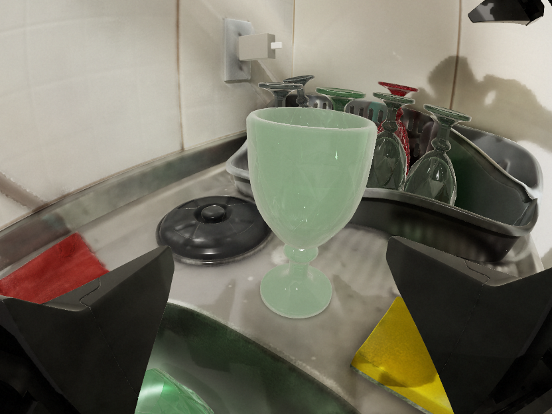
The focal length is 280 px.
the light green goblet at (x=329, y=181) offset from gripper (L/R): Right by 0.029 m.
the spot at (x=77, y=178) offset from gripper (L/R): Left by 0.235 m.
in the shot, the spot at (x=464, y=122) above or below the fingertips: Above.
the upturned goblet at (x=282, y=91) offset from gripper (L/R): Right by 0.025 m.
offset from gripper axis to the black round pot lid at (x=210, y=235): Left by 0.060 m and down by 0.070 m.
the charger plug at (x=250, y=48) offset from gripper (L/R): Left by 0.021 m.
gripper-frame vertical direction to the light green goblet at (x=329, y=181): Up.
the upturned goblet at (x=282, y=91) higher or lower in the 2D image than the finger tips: Higher.
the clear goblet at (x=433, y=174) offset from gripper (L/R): Right by 0.205 m.
